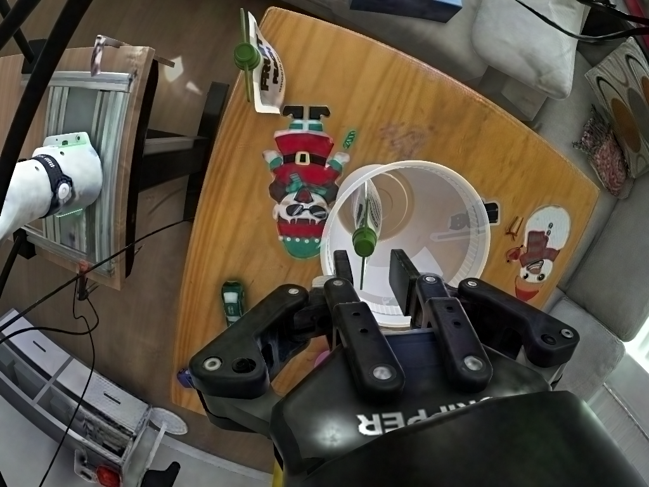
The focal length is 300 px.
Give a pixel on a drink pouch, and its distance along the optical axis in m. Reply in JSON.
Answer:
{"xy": [268, 102], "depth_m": 0.205}

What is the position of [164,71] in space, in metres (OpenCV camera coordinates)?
(-0.707, -0.760, 1.041)

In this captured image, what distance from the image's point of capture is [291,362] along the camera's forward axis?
15.48 inches

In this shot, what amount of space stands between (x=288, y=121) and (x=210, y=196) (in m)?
0.117

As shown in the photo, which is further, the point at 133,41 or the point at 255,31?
the point at 133,41

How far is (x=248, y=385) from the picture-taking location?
73 mm

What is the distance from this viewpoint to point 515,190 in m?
0.310

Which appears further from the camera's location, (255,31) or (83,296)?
(83,296)

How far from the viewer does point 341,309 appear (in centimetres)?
9.7

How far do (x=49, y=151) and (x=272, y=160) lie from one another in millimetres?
493

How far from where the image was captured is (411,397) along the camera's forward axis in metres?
0.068

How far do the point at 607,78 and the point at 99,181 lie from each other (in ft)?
4.866

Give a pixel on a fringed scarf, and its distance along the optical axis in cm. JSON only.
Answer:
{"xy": [616, 167], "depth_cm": 74.6}

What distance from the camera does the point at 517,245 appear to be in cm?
33.5

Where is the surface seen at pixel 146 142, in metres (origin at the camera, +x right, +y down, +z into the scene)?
(-0.456, -0.259, 0.646)

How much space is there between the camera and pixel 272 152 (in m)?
0.297

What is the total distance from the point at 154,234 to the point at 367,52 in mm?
1376

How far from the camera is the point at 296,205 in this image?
0.317m

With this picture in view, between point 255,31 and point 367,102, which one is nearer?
point 255,31
